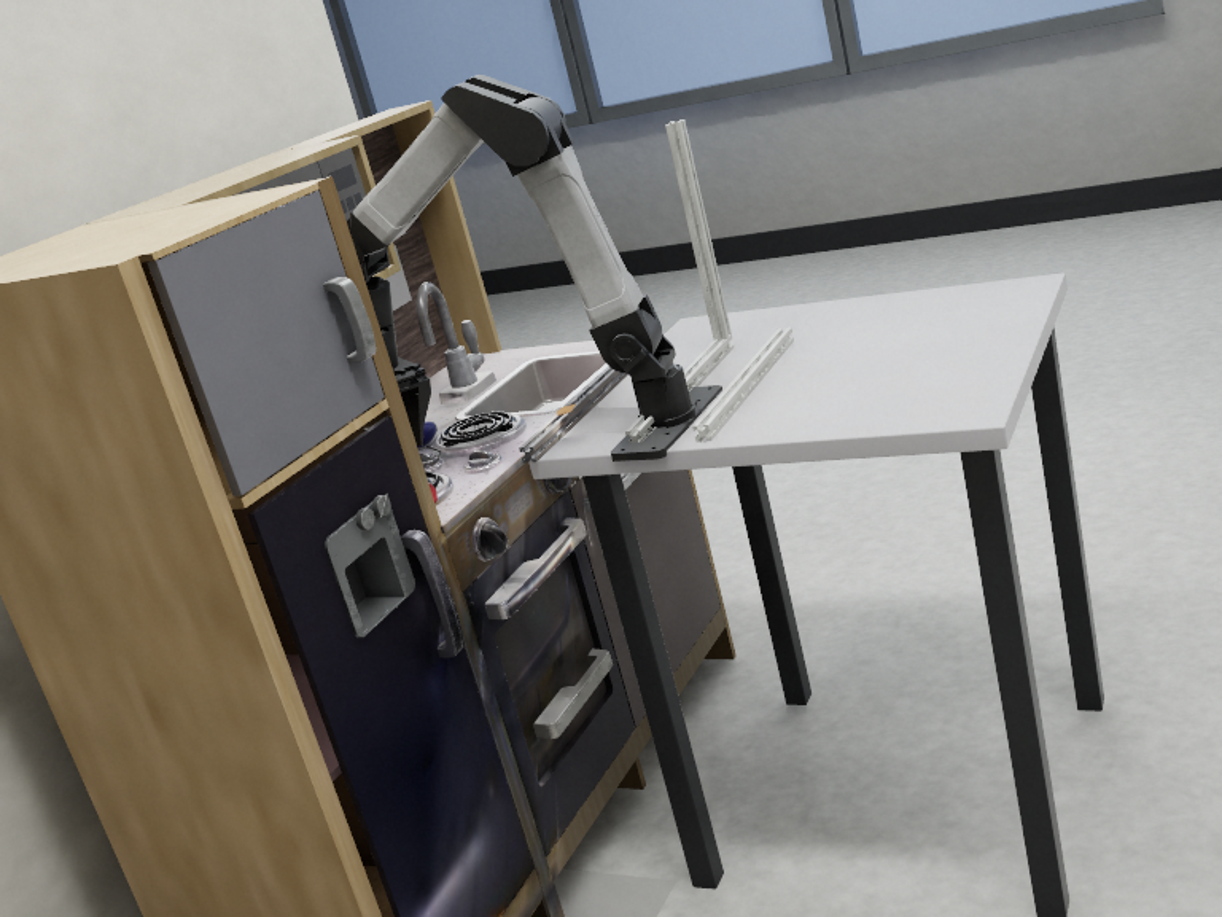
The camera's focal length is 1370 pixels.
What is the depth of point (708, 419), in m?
1.552
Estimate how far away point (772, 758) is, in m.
2.083
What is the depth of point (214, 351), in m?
1.327
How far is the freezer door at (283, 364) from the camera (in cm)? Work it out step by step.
Physical size ≈ 23.8 cm
Endpoints: (231, 228), (314, 443)
Size in pixels = √((314 − 231)² + (443 − 228)²) = 230 px
Distance from the camera = focal length × physical size / size in pixels = 1370 × 23.8 / 230 = 141.8 cm
